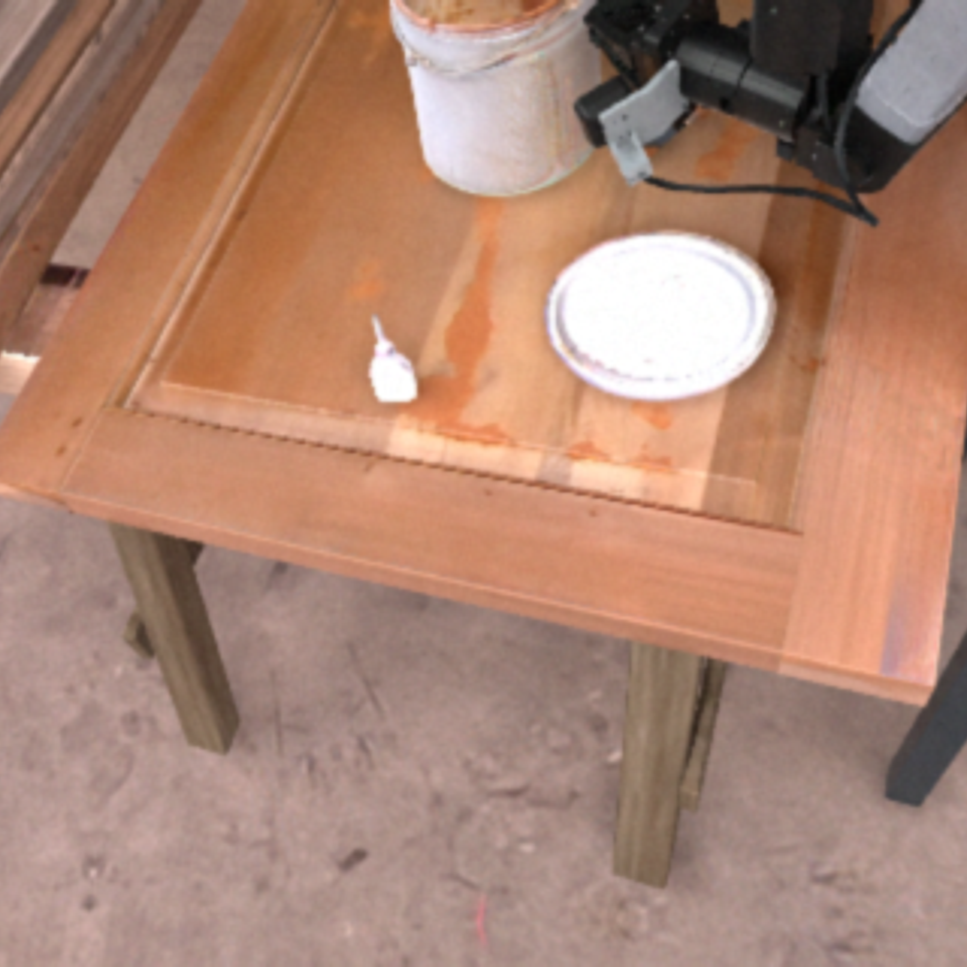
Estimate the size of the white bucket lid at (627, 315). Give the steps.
Physical size ≈ 18.6 cm
Opposite edges: (544, 315), (773, 315)
Size in the image = 773 - 544 = 229 px
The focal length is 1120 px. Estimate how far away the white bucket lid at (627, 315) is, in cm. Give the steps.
Distance from the camera = focal length · physical size / size in the image = 1120 · 18.6 / 229 = 91.0 cm
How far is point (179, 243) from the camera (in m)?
1.141
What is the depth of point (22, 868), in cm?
168.4
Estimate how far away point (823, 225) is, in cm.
97.6
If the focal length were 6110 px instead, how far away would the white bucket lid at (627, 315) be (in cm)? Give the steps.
Distance from the camera = focal length · physical size / size in the image = 6110 · 18.6 / 229 = 496.3 cm
